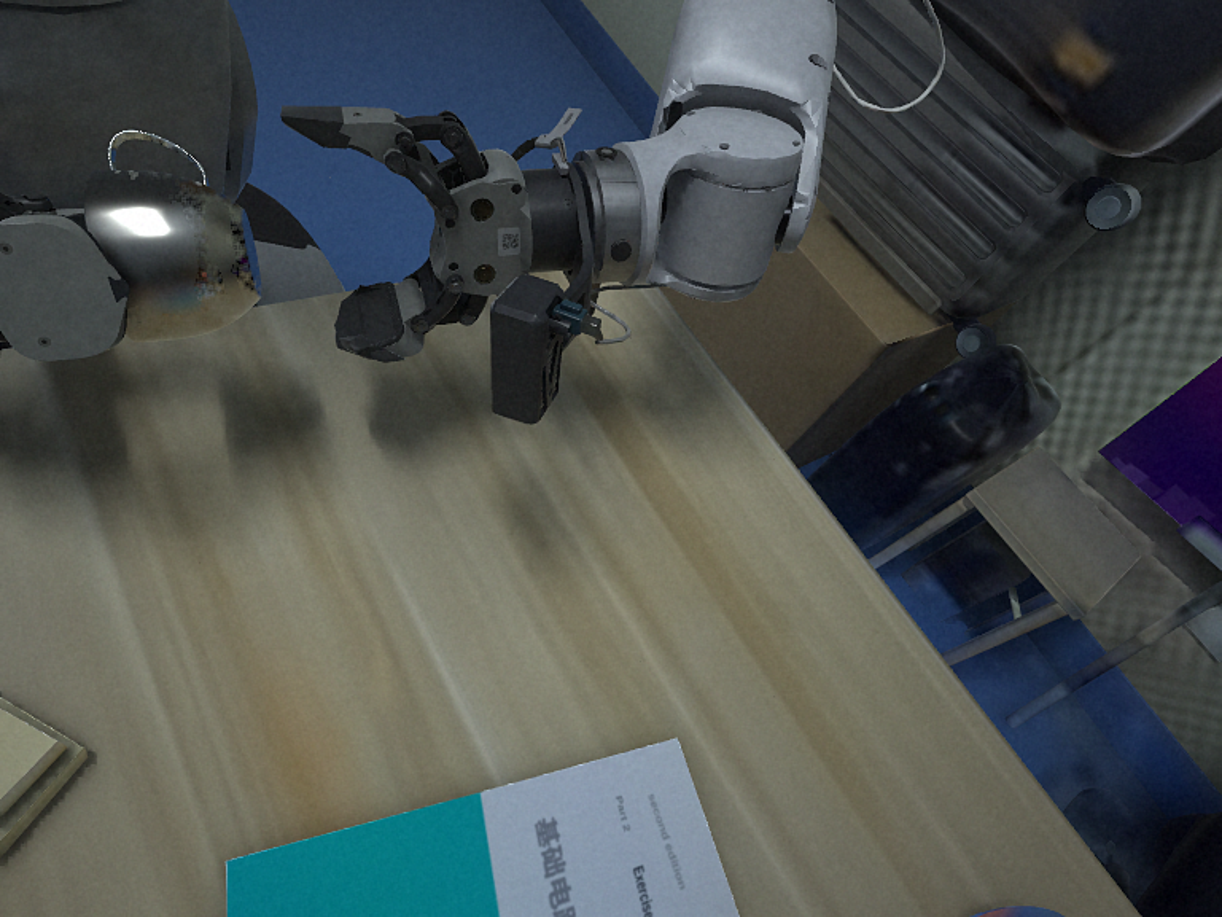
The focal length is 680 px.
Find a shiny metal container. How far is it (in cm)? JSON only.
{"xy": [163, 255], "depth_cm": 30.5}
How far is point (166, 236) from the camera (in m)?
0.305
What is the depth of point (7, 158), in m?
0.425
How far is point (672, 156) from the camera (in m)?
0.381
